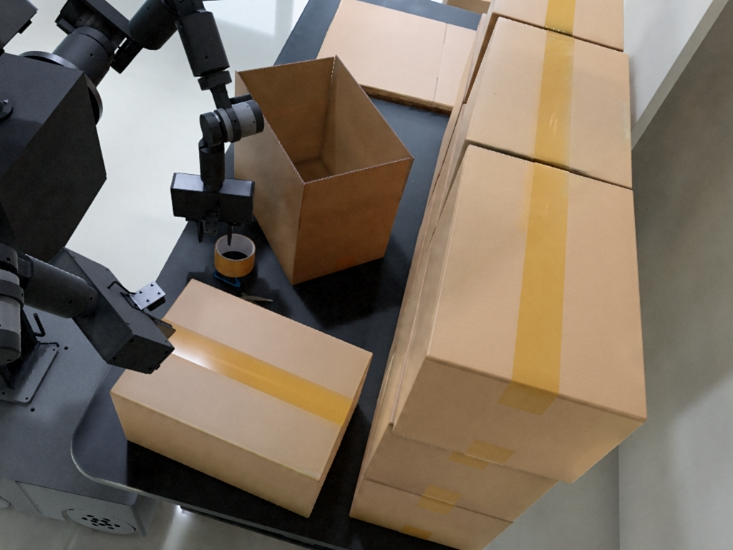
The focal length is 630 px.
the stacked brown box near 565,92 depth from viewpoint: 1004 millimeters
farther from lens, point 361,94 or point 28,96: point 361,94
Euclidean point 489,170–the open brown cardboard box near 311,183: 424 millimeters
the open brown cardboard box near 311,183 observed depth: 1186 millimeters
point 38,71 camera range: 1039 millimeters
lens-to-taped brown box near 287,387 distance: 1052 millimeters
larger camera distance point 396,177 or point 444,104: point 444,104
